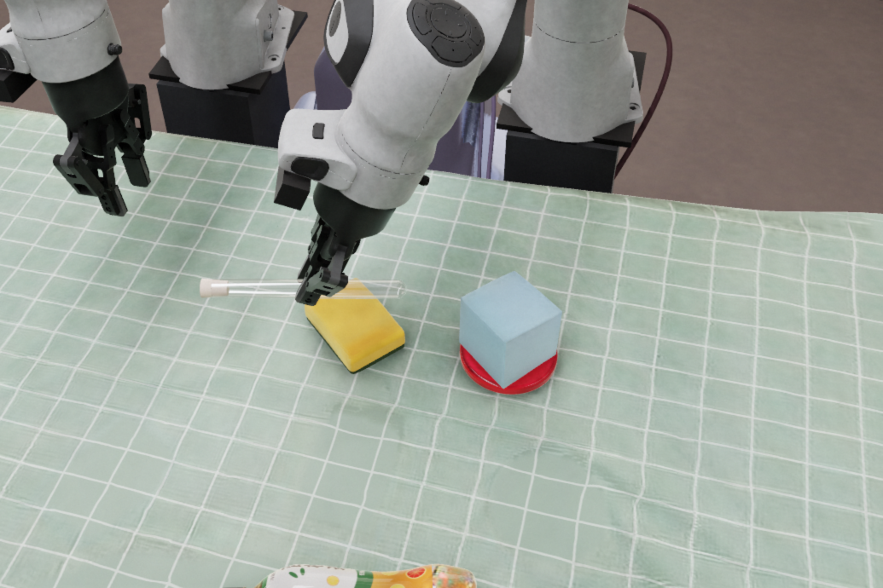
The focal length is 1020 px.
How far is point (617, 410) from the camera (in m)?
0.99
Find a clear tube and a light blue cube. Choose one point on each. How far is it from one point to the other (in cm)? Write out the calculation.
Clear tube: pixel (235, 285), depth ≈ 102.8 cm
Light blue cube: pixel (505, 335), depth ≈ 96.2 cm
Offset in the image plane ≈ 26.4 cm
Depth offset = 102.8 - 96.2 = 6.6 cm
Straight-line distance = √(offset in the image plane² + depth offset²) = √(26.4² + 6.6²) = 27.2 cm
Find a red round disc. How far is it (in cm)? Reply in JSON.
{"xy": [471, 370], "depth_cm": 101.9}
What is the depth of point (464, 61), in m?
0.80
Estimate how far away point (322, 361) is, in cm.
105.1
